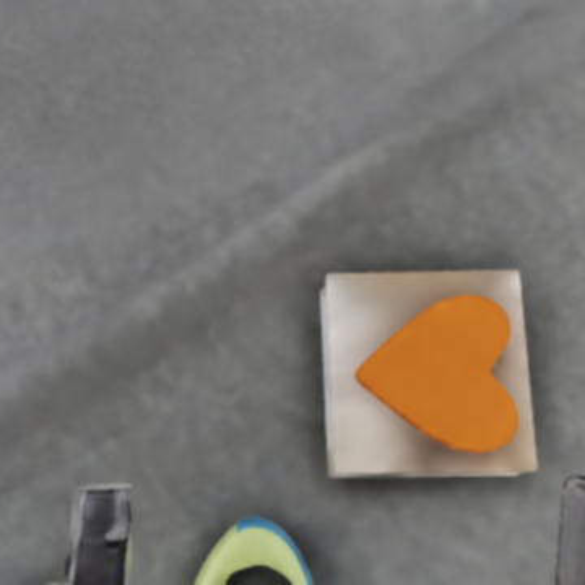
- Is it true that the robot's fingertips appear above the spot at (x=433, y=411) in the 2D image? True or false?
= false
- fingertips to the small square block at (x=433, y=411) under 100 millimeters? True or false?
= true
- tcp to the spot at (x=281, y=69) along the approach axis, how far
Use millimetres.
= 143
